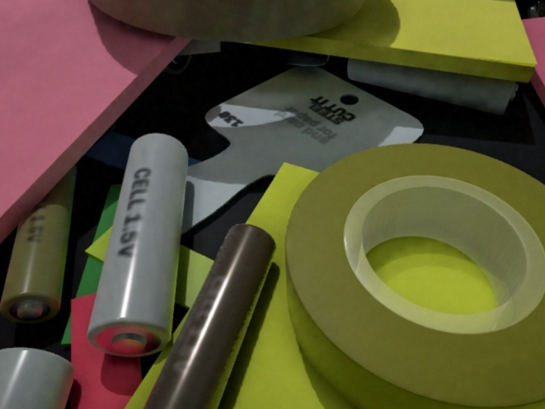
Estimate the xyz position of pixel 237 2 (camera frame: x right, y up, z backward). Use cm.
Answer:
(-0.9, 5.0, -10.9)

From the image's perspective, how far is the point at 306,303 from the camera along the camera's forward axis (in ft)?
0.221

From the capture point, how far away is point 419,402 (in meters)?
0.059

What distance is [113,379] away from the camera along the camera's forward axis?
0.081 m

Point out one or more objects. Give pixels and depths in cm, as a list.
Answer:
- small yellow tape roll (404,349): 6.2 cm
- dark battery (229,304): 7.4 cm
- olive battery (28,293): 8.5 cm
- white battery (134,237): 8.5 cm

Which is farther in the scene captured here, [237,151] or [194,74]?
[194,74]

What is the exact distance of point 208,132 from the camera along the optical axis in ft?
0.441

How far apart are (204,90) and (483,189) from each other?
10.0cm

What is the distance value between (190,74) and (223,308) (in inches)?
4.26

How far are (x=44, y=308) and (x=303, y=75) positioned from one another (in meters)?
0.104

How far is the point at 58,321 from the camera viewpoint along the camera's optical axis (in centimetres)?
9.3

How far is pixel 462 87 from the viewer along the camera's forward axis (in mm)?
128

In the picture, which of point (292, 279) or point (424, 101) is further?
point (424, 101)

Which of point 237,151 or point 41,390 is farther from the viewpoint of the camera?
point 237,151

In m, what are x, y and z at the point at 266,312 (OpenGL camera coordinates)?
(-0.001, -0.020, -0.084)

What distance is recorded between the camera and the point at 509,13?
138mm

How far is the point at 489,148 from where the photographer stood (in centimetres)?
12.3
